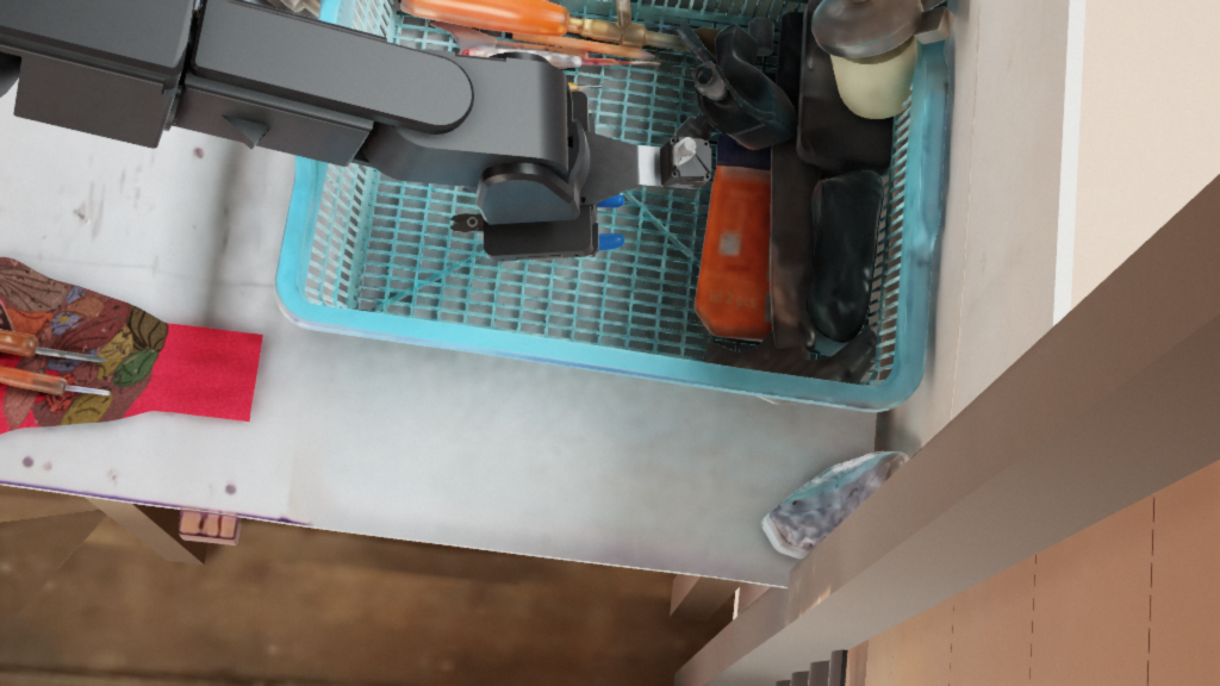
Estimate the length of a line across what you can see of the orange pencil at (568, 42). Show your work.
True span ~ 10.1 cm
Opposite edges: (512, 33), (655, 56)
Apparent span = sqrt((655 - 512)**2 + (56 - 33)**2) = 145 px
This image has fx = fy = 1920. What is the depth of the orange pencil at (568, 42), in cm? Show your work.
Distance from the camera = focal length * true span / apparent span = 1920 * 10.1 / 145 = 133.7 cm
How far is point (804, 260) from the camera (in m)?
1.271
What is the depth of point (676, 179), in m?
1.141
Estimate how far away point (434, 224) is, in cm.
131.1
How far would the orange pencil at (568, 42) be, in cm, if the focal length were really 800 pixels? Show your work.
Distance from the camera = focal length * true span / apparent span = 800 * 10.1 / 145 = 55.7 cm
